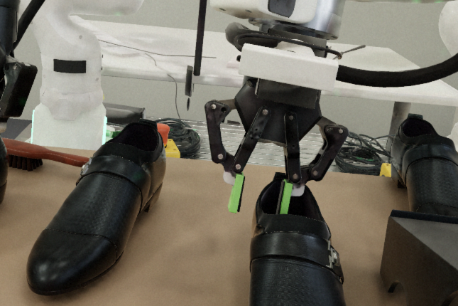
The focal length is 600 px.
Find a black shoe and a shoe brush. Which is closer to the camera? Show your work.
Black shoe: at (102, 210), depth ≈ 60.9 cm
Shoe brush: at (24, 151), depth ≈ 81.4 cm
Compare the depths: 60.9 < 81.4
Answer: black shoe
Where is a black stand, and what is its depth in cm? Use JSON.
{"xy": [456, 252], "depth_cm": 50.9}
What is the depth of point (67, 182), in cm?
79.9
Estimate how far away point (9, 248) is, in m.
0.629
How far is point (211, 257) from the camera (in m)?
0.650
